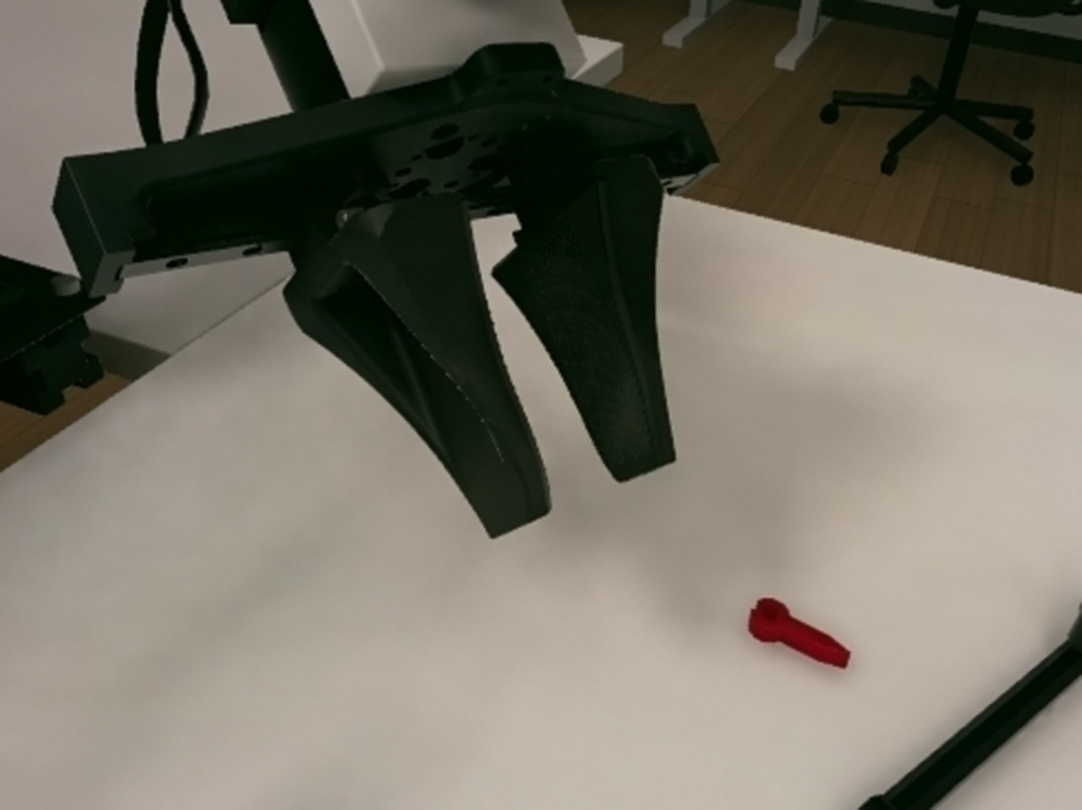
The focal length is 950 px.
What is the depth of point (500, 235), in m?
0.52
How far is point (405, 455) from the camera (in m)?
0.37
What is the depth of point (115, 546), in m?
0.32
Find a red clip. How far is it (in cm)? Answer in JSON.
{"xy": [765, 623], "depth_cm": 31.0}
